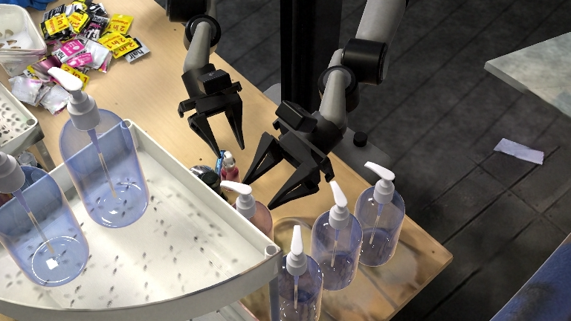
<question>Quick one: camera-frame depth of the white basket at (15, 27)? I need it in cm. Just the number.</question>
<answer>130.8</answer>
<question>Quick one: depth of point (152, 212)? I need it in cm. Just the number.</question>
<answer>74.7</answer>
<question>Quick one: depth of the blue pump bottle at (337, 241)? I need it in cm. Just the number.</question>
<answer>88.5</answer>
